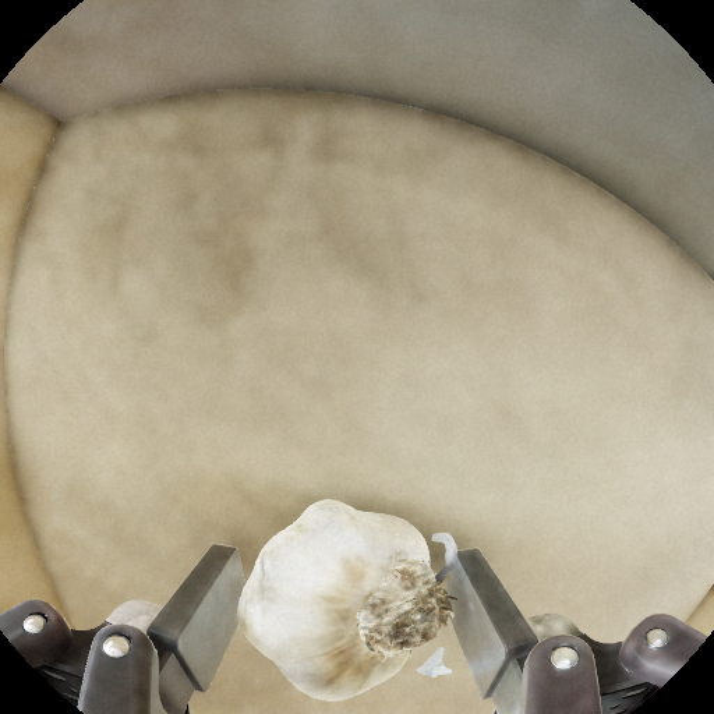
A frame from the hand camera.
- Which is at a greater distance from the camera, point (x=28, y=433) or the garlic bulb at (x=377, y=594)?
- point (x=28, y=433)
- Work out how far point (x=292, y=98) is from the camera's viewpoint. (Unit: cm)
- 7 cm
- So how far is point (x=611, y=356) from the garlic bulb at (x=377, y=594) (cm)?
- 10 cm
